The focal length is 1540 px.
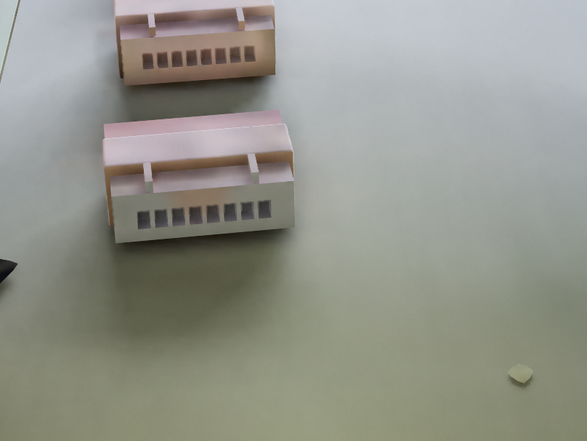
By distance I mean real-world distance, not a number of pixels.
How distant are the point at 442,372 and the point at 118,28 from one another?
10.8 cm

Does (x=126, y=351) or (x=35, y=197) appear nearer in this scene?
(x=126, y=351)

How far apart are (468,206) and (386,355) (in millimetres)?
43

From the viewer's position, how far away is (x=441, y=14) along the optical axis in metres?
0.324

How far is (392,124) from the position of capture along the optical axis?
286mm

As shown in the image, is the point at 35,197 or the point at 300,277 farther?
the point at 35,197

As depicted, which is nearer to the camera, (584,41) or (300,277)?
(300,277)

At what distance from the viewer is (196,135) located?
0.840ft

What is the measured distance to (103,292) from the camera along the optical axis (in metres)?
0.243

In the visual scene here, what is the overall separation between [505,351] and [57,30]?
5.37 inches

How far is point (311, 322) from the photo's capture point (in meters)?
0.235

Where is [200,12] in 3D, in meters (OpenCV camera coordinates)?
(-0.018, -0.040, 0.297)

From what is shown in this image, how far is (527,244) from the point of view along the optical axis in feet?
0.826

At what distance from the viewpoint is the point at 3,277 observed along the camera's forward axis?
244 millimetres

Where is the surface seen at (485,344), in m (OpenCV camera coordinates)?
(0.029, 0.018, 0.230)

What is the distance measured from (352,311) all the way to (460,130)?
5.9 cm

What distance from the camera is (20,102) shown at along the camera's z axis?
0.296m

